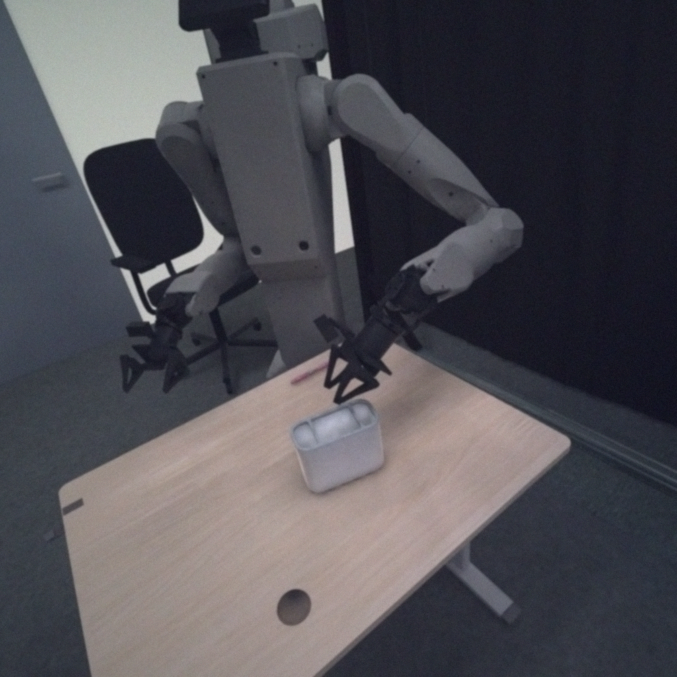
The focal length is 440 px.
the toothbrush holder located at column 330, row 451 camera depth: 0.7 m.
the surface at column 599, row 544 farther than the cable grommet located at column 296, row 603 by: 0.6 m.
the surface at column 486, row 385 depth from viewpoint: 1.8 m.
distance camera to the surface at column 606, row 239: 1.5 m.
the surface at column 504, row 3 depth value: 1.4 m.
